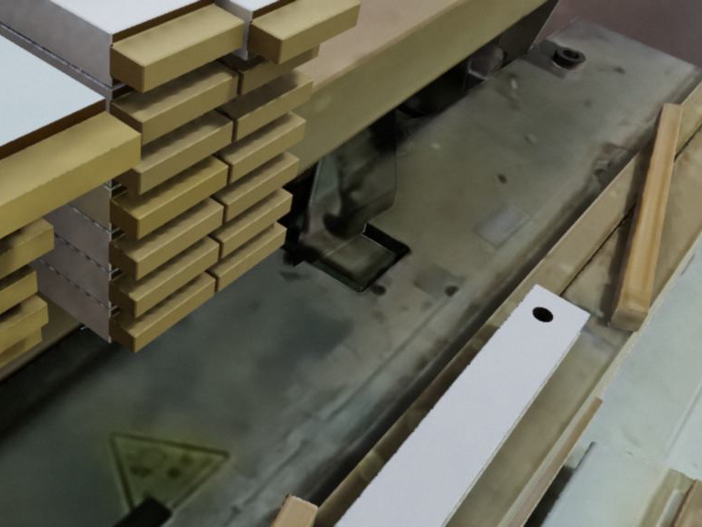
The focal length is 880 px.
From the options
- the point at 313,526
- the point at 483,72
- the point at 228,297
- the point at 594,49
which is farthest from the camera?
the point at 594,49

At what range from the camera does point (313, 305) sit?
15.57 inches

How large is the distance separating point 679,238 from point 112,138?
0.36 m

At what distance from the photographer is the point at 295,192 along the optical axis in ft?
1.49

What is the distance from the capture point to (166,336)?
1.198 ft

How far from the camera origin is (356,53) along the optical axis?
0.896 ft

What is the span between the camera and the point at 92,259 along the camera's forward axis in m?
0.16

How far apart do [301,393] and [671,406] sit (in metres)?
0.22

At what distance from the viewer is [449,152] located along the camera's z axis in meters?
0.51

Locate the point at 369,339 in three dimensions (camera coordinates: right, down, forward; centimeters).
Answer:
(0.8, 3.4, 38.6)

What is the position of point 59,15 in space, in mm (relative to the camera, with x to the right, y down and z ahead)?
(-43, -37, 129)

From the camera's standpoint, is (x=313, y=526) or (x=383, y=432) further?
(x=383, y=432)

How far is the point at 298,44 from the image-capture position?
142mm

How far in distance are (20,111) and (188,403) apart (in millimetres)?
246

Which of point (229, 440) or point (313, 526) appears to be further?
point (229, 440)

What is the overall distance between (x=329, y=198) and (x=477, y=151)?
122 millimetres

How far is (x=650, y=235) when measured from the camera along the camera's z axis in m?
0.40
